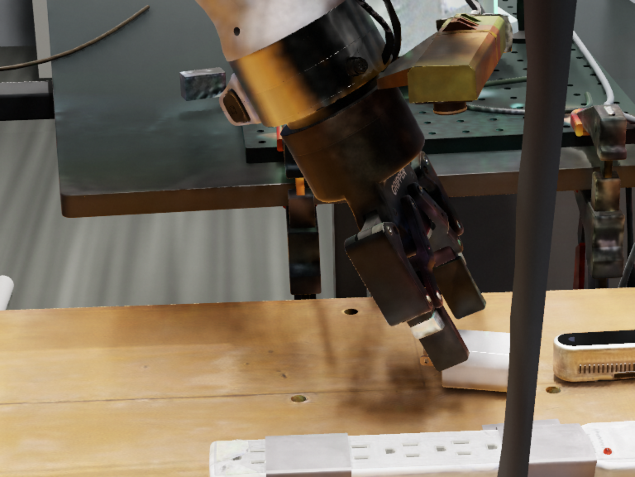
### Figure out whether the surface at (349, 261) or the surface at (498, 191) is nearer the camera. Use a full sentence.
Depth-wise, of the surface at (498, 191) and the surface at (349, 261), the nearer is the surface at (498, 191).

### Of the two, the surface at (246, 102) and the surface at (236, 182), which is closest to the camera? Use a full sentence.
Of the surface at (246, 102) and the surface at (236, 182), nearest the camera position is the surface at (246, 102).

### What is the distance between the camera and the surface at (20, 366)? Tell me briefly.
The depth at the surface at (20, 366) is 1.10 meters.

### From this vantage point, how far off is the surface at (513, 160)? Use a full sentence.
From where the picture was taken, the surface at (513, 160) is about 1.23 meters away.

